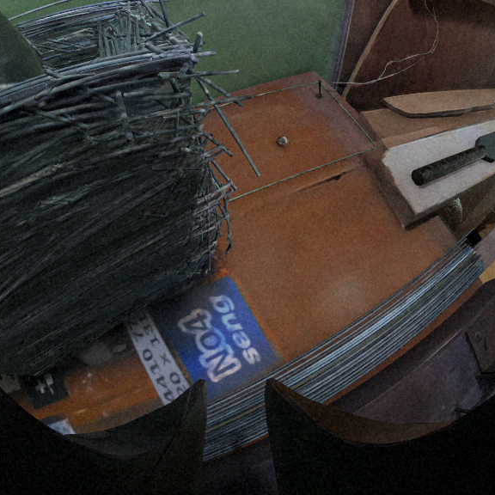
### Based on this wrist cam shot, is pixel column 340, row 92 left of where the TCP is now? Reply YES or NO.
NO

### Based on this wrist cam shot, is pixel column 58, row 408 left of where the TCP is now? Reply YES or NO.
YES

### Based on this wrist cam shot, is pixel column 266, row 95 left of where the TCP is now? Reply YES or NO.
NO

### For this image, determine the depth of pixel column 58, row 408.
8.7in

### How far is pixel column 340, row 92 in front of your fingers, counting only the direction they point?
15.1in

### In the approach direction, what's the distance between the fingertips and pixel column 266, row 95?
13.0in

